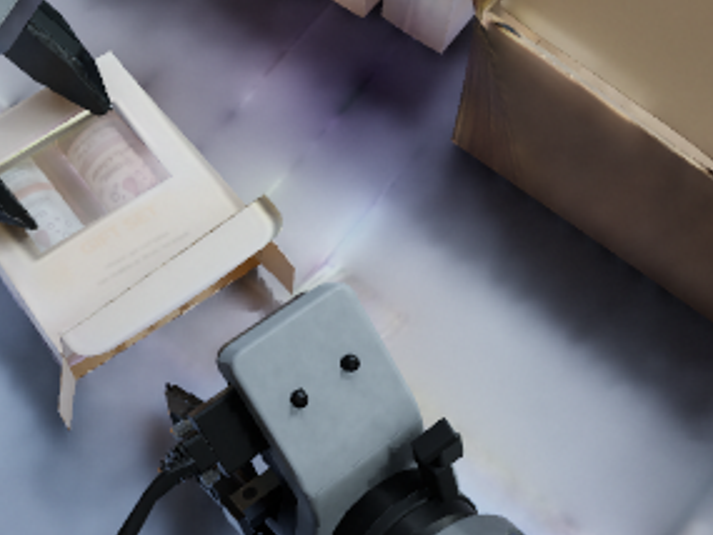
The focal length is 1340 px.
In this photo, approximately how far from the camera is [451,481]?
0.428 m

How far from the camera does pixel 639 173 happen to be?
518 mm

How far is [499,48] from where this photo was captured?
0.518 metres

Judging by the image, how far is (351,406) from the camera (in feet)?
1.367

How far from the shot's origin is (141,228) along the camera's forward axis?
20.72 inches

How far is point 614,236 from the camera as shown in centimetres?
56.6

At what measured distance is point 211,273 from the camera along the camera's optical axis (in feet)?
1.582

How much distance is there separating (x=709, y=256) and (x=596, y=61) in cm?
9.4

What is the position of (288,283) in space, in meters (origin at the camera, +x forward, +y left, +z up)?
(0.546, 0.028, -0.007)

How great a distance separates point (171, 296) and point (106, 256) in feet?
0.181

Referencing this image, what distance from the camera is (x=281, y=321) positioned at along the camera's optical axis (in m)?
0.408

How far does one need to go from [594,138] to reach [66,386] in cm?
22.5

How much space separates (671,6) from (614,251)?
0.125 metres

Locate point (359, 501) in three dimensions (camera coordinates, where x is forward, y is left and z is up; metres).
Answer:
(0.435, -0.001, -0.076)

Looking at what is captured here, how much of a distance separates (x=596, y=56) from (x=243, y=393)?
7.61 inches

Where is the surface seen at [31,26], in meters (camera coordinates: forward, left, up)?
(0.508, 0.123, 0.091)

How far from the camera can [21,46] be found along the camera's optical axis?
0.519m
